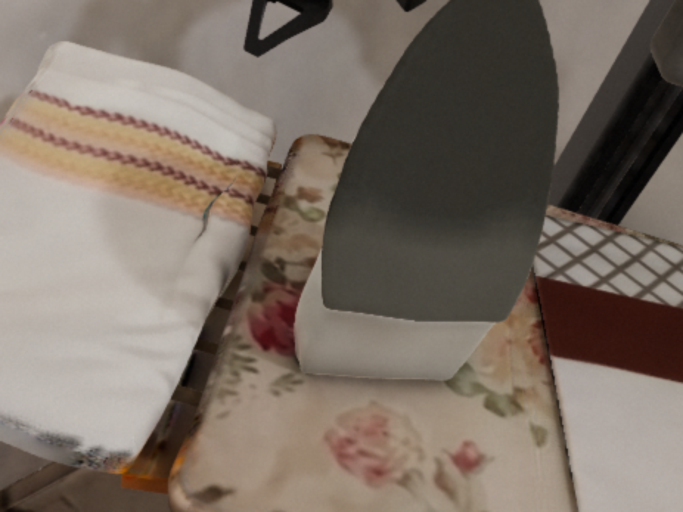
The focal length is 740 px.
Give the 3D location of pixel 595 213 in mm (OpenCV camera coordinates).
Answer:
(382, -65, 1117)

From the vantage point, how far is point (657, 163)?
1.045 m

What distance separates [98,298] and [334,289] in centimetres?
16.9

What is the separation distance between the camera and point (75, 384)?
1.375 feet

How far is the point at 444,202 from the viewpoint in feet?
1.246

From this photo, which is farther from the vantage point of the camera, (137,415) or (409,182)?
(137,415)

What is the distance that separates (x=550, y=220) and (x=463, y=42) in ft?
1.070

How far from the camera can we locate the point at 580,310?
566 millimetres

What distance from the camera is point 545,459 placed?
46.9 cm

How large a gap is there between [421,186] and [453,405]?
172 millimetres

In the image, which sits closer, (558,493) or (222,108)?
(558,493)

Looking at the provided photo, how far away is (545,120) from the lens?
0.365m

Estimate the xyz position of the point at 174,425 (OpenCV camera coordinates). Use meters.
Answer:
(-0.100, 0.102, 0.449)

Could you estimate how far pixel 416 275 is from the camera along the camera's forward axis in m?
0.394

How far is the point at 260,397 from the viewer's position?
1.476 feet

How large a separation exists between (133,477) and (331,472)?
11.1 centimetres
